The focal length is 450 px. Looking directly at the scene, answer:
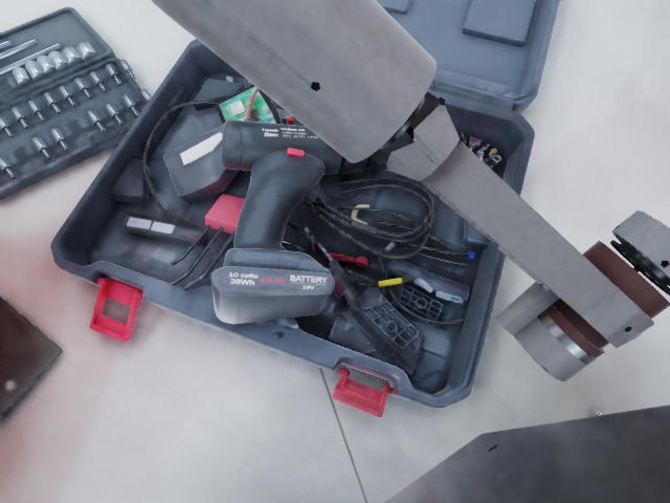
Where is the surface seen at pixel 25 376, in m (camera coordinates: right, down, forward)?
(-0.291, 0.118, 0.426)

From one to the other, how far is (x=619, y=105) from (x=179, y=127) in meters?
0.534

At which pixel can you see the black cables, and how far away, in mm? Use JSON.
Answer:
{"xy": [430, 211], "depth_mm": 466}

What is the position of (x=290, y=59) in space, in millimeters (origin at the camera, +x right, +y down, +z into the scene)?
(-15, -66, 155)

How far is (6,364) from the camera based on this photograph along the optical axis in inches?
16.93

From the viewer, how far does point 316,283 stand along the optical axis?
1.179 ft

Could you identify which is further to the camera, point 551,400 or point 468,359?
point 551,400

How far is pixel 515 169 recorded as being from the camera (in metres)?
0.466

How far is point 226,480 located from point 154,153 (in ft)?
1.183

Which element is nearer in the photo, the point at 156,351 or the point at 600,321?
the point at 600,321

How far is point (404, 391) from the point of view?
0.374m

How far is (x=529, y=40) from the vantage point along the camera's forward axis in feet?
1.940

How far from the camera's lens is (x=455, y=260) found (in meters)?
0.464

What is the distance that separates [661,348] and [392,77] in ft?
1.396

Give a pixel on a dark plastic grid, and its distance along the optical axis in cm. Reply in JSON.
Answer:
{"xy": [424, 307], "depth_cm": 43.4}

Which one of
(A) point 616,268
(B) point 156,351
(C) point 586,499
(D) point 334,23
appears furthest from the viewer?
(B) point 156,351

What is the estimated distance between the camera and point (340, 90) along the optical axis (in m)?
0.161

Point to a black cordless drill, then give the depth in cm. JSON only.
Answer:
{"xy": [283, 162], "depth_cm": 43.3}

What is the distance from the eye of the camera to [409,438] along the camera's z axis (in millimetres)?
403

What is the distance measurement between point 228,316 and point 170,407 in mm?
117

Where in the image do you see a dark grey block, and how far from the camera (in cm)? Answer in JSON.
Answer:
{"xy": [188, 176], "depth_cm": 47.7}
